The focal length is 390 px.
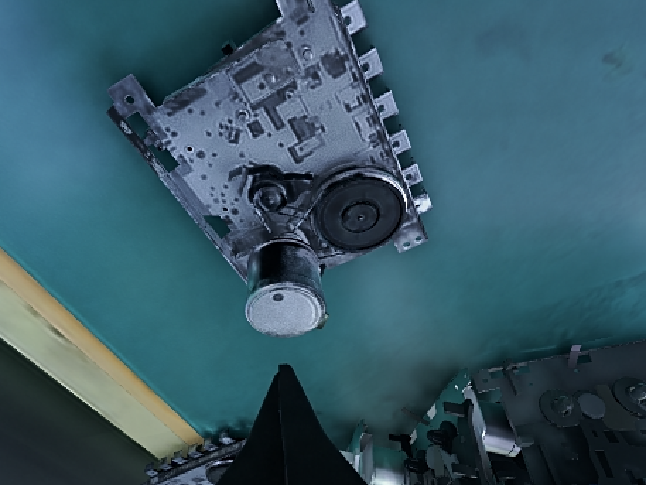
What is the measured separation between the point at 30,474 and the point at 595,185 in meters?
0.50

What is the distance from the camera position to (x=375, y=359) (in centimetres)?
26.6

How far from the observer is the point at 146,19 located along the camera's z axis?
0.396 feet

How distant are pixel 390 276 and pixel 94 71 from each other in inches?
6.62

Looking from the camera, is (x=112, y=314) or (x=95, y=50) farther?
(x=112, y=314)

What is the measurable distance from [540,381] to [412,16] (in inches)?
9.50

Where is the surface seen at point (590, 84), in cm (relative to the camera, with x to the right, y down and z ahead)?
(10.3, -6.3, 15.9)

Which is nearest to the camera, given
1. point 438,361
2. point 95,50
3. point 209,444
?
point 95,50

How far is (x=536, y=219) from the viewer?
20.2 centimetres

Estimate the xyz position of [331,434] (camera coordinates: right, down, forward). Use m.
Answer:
(0.003, 0.154, 0.328)

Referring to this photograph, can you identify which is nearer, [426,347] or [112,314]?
[112,314]

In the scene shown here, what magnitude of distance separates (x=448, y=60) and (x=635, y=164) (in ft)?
0.35

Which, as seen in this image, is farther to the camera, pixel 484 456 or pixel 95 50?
pixel 484 456

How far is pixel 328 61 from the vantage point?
12.7 cm

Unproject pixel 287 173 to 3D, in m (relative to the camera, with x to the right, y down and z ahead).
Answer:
(-0.015, -0.029, 0.152)

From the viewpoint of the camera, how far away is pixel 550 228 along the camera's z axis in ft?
0.68

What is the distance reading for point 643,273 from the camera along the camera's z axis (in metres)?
0.24

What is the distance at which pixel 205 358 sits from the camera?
246mm

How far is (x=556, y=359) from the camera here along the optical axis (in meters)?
0.28

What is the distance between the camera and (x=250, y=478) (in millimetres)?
64

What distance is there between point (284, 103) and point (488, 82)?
0.264 ft

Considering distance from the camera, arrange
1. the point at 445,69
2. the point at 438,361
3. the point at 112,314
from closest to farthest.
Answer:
the point at 445,69 < the point at 112,314 < the point at 438,361

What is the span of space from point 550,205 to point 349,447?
247 mm
